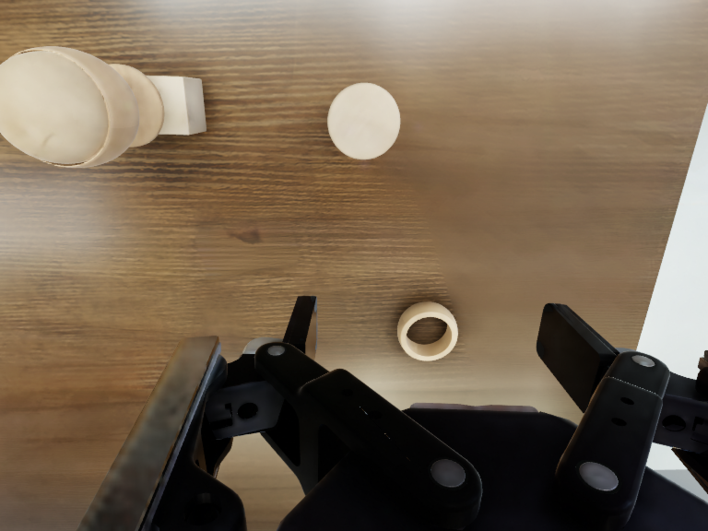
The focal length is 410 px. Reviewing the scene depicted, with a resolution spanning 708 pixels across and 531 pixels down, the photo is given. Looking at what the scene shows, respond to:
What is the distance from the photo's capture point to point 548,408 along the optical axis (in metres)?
0.332

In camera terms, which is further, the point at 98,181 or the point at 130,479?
the point at 98,181

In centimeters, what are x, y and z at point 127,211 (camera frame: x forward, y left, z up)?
(27.2, 14.9, 3.6)

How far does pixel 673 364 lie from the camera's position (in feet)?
3.781

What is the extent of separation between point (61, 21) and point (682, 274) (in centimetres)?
130.2

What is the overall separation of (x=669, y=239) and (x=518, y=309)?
0.977m

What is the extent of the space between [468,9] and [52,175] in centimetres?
27.2

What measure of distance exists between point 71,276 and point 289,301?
153mm

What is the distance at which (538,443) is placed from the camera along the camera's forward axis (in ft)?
0.279

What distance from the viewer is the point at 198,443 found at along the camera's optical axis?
0.287ft

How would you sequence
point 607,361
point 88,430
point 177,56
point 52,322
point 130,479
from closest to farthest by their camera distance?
point 130,479, point 607,361, point 177,56, point 52,322, point 88,430

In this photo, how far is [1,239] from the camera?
0.917 ft

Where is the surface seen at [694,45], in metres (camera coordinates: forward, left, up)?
(0.235, -0.194, 0.125)

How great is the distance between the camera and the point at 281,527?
68mm

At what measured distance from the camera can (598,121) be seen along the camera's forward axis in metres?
0.250

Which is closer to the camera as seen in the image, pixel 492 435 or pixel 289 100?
pixel 492 435

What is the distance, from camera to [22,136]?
6.02 inches
